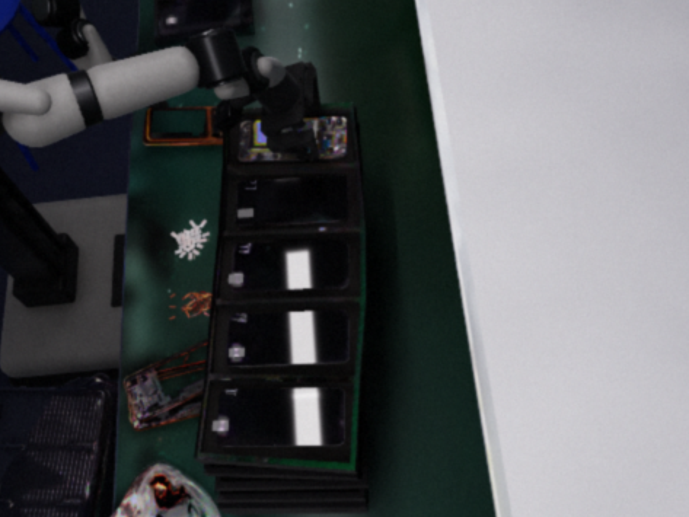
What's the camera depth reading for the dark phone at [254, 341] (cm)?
~107.3 cm
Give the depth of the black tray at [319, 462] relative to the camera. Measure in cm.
~98.8 cm
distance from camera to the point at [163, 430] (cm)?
~126.6 cm
